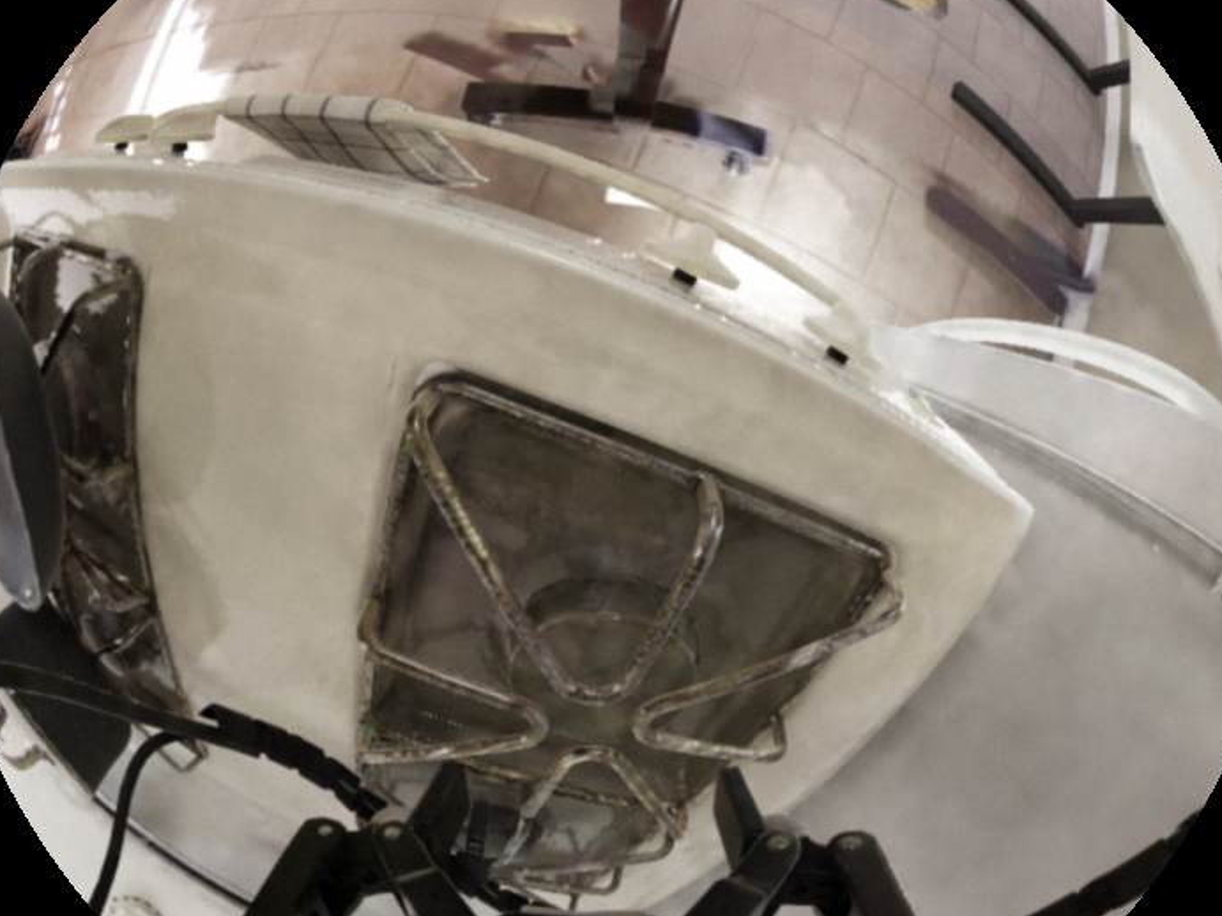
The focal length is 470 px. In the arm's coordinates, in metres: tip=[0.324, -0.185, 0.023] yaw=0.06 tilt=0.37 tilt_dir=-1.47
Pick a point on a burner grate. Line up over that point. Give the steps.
Burner grate: at (743, 678)
Spot straight below the gripper: (593, 676)
Error right in the picture ≈ 0.059 m
Error up in the picture ≈ 0.017 m
Picture right, in the arm's axes = (cos(yaw), sin(yaw)) = (cos(0.06), sin(0.06)) = (0.998, 0.060)
Picture up, in the arm's axes = (-sin(yaw), cos(yaw)) = (-0.060, 0.998)
Move = error right × picture right + error up × picture up = 0.059 × (0.998, 0.060) + 0.017 × (-0.060, 0.998) = (0.058, 0.021) m
New position = tip + move = (0.324, -0.185) + (0.058, 0.021) = (0.382, -0.164) m
Distance to move = √(0.058² + 0.021²) = 0.062 m
Lined up to begin with (within 0.02 m)? 0.062 ≥ 0.02, so no
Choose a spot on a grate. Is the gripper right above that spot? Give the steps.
Grate: at (625, 860)
Spot straight below the gripper: (593, 676)
Error right in the picture ≈ 0.017 m
Error up in the picture ≈ -0.174 m
Picture right, in the arm's axes = (cos(yaw), sin(yaw)) = (cos(0.06), sin(0.06)) = (0.998, 0.060)
Picture up, in the arm's axes = (-sin(yaw), cos(yaw)) = (-0.060, 0.998)
Move = error right × picture right + error up × picture up = 0.017 × (0.998, 0.060) + (-0.174) × (-0.060, 0.998) = (0.027, -0.173) m
New position = tip + move = (0.324, -0.185) + (0.027, -0.173) = (0.351, -0.358) m
Distance to move = √(0.027² + (-0.173)²) = 0.175 m
Lined up (within 0.02 m)? 0.175 ≥ 0.02, so no
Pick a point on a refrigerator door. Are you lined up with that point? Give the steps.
Refrigerator door: at (1019, 419)
Spot straight below the gripper: (593, 676)
Error right in the picture ≈ 0.273 m
Error up in the picture ≈ 0.106 m
Picture right, in the arm's axes = (cos(yaw), sin(yaw)) = (cos(0.06), sin(0.06)) = (0.998, 0.060)
Picture up, in the arm's axes = (-sin(yaw), cos(yaw)) = (-0.060, 0.998)
Move = error right × picture right + error up × picture up = 0.273 × (0.998, 0.060) + 0.106 × (-0.060, 0.998) = (0.266, 0.122) m
New position = tip + move = (0.324, -0.185) + (0.266, 0.122) = (0.590, -0.063) m
Distance to move = √(0.266² + 0.122²) = 0.293 m
Lined up (within 0.02 m)? 0.293 ≥ 0.02, so no
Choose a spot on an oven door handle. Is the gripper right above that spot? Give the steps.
Oven door handle: at (809, 285)
Spot straight below the gripper: (593, 676)
Error right in the picture ≈ 0.134 m
Error up in the picture ≈ 0.169 m
Picture right, in the arm's axes = (cos(yaw), sin(yaw)) = (cos(0.06), sin(0.06)) = (0.998, 0.060)
Picture up, in the arm's axes = (-sin(yaw), cos(yaw)) = (-0.060, 0.998)
Move = error right × picture right + error up × picture up = 0.134 × (0.998, 0.060) + 0.169 × (-0.060, 0.998) = (0.124, 0.177) m
New position = tip + move = (0.324, -0.185) + (0.124, 0.177) = (0.448, -0.008) m
Distance to move = √(0.124² + 0.177²) = 0.216 m
Lined up (within 0.02 m)? 0.216 ≥ 0.02, so no
